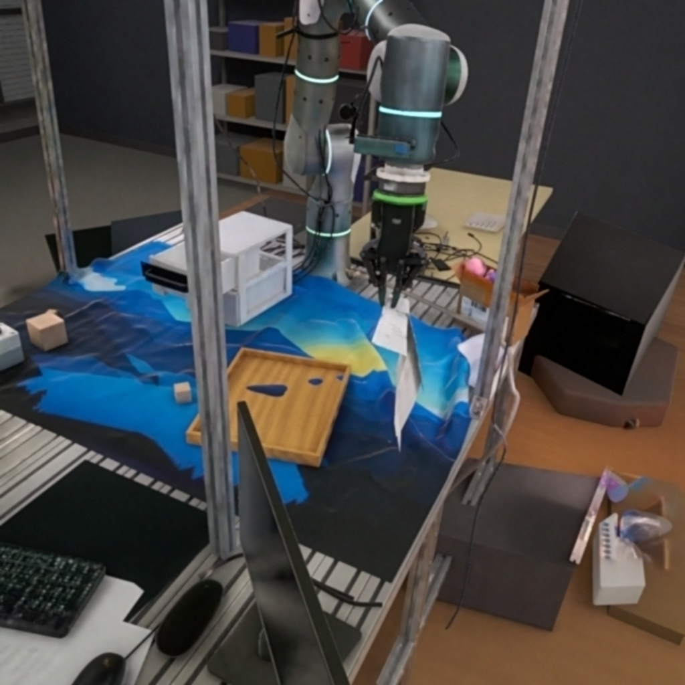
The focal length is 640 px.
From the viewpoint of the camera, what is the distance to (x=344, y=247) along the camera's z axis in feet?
5.798

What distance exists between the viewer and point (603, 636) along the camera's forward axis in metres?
1.775

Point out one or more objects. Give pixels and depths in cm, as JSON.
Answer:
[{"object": "monitor", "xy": [293, 645], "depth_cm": 64.0}, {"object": "black keyboard", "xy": [53, 580], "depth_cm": 93.5}, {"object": "wooden tray wall", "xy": [342, 389], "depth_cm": 137.0}, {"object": "computer mouse", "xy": [209, 599], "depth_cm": 91.5}, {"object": "white drawer cabinet", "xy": [240, 226], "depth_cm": 166.5}, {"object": "paper sheet", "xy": [399, 320], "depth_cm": 114.5}]

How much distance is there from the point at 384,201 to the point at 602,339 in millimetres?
1751

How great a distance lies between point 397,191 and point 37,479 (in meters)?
0.799

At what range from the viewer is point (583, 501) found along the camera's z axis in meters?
2.041

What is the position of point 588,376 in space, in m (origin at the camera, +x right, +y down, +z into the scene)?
(1.006, 0.138, 2.634)

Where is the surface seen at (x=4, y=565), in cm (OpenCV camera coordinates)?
(-49.8, 32.9, 94.9)

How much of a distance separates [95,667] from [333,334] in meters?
0.947

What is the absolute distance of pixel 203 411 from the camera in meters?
0.868

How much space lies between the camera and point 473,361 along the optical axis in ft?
4.781

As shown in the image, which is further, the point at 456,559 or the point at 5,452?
the point at 456,559

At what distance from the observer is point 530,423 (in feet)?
8.466

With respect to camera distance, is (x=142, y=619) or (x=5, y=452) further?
(x=5, y=452)

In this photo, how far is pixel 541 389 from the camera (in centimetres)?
275.4

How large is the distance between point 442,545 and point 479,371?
62.7 cm

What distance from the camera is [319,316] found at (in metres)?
1.690

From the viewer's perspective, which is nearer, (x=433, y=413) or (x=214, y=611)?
(x=214, y=611)
